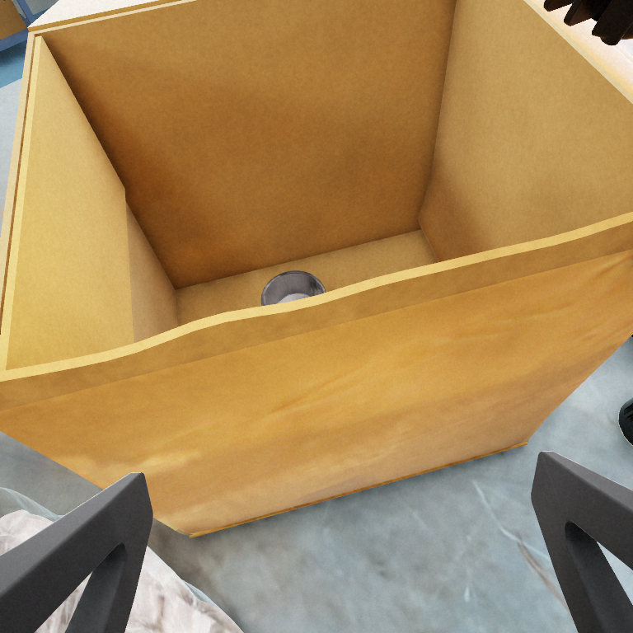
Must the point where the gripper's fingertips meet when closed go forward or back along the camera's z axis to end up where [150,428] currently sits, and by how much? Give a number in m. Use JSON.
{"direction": "forward", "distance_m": 0.066}

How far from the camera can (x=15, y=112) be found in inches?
25.84

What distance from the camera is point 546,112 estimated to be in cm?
24.0

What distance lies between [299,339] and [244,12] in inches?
8.91

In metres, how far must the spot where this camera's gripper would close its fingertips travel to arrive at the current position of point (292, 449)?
0.127

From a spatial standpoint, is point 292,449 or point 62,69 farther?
point 62,69

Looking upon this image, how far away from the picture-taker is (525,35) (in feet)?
0.792

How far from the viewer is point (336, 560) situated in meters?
0.334

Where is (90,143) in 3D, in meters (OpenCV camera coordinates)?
(-0.140, -0.107, 0.294)

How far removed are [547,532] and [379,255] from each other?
0.380 meters

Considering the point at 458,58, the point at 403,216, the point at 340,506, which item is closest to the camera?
the point at 458,58

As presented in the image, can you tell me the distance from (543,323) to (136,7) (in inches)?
10.61

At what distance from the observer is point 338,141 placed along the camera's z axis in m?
0.367

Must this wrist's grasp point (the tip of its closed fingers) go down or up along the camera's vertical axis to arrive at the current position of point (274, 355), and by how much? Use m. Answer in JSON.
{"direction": "up", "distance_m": 0.026}

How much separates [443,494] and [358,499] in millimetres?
63

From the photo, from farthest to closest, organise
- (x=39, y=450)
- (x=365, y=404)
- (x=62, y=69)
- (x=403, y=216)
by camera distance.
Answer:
1. (x=403, y=216)
2. (x=62, y=69)
3. (x=365, y=404)
4. (x=39, y=450)

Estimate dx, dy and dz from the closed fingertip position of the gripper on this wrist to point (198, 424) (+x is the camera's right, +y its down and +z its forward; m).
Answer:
(-0.051, 0.003, 0.072)

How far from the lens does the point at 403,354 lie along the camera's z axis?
174 mm

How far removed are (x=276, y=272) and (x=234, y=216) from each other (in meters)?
0.080

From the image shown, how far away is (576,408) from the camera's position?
0.377m

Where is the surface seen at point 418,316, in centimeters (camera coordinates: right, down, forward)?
(3.3, 0.0, 15.4)

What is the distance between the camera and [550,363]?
8.68 inches

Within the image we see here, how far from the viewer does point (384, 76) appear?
330 millimetres

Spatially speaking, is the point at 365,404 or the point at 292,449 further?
the point at 292,449

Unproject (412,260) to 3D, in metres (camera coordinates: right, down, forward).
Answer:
(0.093, -0.055, 0.460)

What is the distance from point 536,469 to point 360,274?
35.7 centimetres

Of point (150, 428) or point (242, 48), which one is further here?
point (242, 48)
